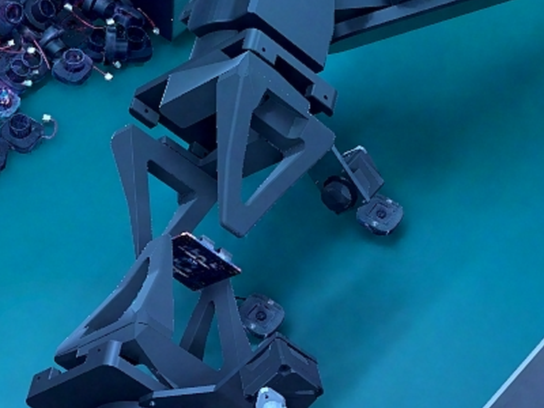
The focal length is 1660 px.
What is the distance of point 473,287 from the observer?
101.4 cm

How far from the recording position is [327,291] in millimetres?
1004

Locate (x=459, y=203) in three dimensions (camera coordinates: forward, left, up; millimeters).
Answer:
(1051, -118, 0)

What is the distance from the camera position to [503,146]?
1082mm

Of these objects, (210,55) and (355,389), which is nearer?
(210,55)

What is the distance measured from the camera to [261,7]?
865 mm

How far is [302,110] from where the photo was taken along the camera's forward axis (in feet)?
2.744

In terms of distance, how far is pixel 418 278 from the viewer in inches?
39.95

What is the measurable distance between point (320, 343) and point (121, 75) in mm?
240

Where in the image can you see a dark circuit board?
[212, 265]

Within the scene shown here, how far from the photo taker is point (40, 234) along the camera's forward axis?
101.5 cm

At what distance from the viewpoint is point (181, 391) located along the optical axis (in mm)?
732

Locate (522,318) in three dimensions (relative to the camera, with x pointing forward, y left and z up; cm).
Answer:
(100.2, -15.0, -6.9)

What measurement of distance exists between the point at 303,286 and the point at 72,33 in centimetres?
23.9

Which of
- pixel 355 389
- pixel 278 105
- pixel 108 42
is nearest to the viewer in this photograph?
pixel 278 105

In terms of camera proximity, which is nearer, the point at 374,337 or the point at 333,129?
the point at 374,337

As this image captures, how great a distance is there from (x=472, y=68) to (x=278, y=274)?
0.218 m

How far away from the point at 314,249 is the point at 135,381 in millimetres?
304
